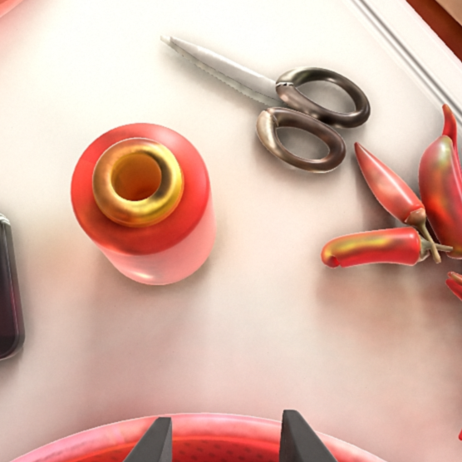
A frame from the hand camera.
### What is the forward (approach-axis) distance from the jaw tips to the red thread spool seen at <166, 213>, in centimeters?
9.5 centimeters

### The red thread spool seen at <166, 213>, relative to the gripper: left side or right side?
left

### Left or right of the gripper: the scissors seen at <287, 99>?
right

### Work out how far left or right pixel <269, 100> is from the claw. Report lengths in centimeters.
right 2.3 centimeters

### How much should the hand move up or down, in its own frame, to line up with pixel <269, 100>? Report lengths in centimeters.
up 4.2 centimeters

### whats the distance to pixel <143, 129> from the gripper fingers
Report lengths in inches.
5.1 inches

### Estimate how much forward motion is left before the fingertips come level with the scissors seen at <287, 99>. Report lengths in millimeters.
218 millimeters

